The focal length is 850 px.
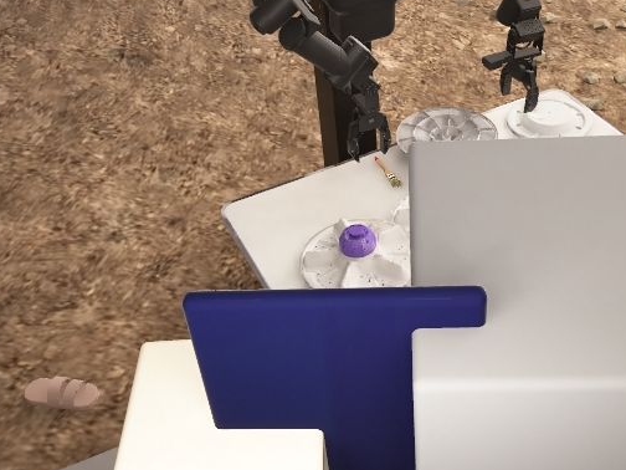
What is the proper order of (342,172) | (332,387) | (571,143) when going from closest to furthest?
(332,387) → (571,143) → (342,172)

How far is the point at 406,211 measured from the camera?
2.32 m

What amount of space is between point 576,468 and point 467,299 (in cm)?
26.5

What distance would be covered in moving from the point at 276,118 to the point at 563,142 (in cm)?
288.8

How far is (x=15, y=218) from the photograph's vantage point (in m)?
3.71

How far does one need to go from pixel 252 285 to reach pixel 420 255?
7.011 ft

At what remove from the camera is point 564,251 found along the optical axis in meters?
1.13

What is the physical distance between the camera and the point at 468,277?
1109 mm

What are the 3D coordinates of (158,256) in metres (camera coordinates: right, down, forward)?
(-0.614, 0.086, 3.427)

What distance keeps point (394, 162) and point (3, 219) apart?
194.4 cm

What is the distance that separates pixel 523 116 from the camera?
2664 millimetres

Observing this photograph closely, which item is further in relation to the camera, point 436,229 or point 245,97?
point 245,97

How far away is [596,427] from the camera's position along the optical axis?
1.01m

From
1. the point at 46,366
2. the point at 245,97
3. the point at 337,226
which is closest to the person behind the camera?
the point at 337,226

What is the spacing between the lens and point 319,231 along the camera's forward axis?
7.676 feet

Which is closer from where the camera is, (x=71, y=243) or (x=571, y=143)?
(x=571, y=143)

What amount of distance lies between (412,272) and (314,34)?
1099mm

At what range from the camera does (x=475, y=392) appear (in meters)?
0.98

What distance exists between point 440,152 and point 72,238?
254.4cm

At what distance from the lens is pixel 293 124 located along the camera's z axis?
4.06 meters

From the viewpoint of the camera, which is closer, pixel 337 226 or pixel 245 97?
pixel 337 226

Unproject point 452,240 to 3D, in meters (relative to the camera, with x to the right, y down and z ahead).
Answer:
(0.192, 0.008, 1.167)

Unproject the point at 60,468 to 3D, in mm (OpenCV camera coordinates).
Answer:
(-785, 723, 2710)
